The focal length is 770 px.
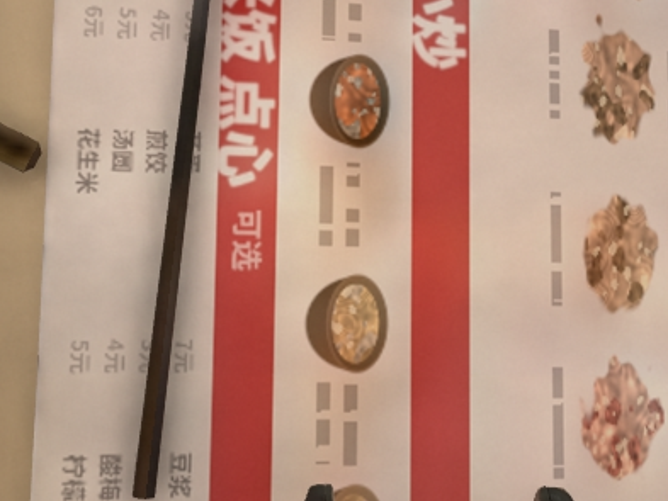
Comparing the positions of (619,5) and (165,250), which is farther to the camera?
(619,5)

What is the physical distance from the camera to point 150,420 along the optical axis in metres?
0.220

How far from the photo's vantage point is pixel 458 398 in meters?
0.239

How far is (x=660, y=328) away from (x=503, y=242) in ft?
0.195

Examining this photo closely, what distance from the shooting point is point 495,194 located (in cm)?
24.6

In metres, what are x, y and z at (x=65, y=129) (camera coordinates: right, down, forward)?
(-0.081, -0.036, 0.232)

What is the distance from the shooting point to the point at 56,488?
22.1 cm

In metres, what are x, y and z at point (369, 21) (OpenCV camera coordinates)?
(0.012, -0.074, 0.247)

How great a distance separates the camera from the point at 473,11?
0.251 meters

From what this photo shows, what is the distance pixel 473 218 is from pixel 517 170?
22mm

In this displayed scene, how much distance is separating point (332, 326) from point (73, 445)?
8.3 cm

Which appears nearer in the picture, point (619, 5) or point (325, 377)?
point (325, 377)

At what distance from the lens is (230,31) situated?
0.241 m

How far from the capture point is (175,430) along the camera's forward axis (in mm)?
227

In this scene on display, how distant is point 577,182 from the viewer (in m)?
0.250

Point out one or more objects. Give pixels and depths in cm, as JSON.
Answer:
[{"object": "red charging cable", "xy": [12, 153], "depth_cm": 22.3}, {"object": "chopstick", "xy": [157, 377], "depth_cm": 22.2}]
